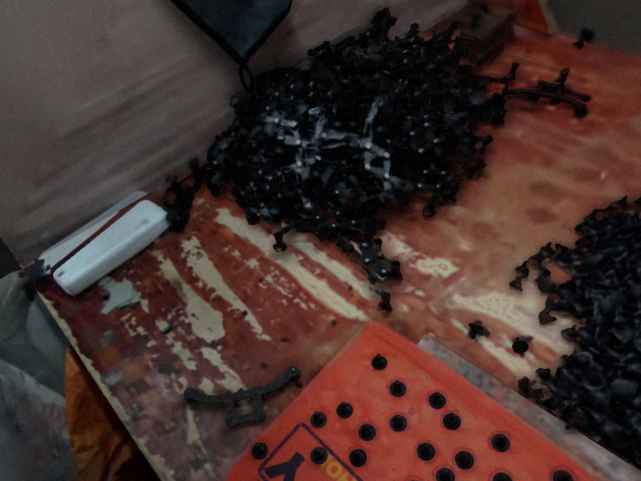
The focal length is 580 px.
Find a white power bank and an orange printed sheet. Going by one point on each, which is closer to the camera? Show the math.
White power bank: at (71, 273), depth: about 66.2 cm
Orange printed sheet: at (277, 473), depth: about 46.5 cm
Compare the depths: 46.5 < 66.2
Answer: orange printed sheet
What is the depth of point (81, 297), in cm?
64.7
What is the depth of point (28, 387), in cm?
83.1
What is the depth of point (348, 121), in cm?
64.0
